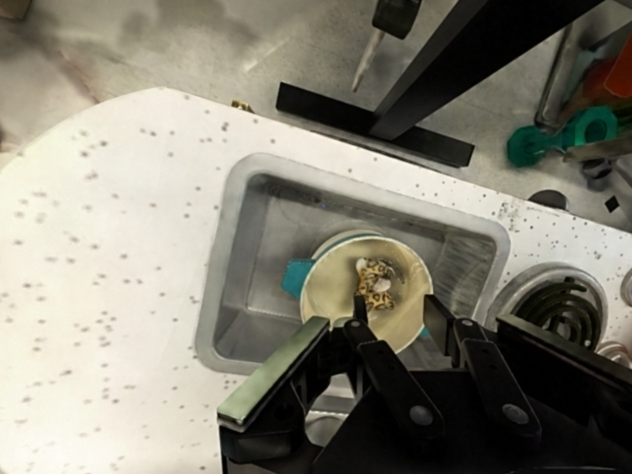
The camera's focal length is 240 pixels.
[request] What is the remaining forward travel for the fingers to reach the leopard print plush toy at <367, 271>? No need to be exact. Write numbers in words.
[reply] three inches
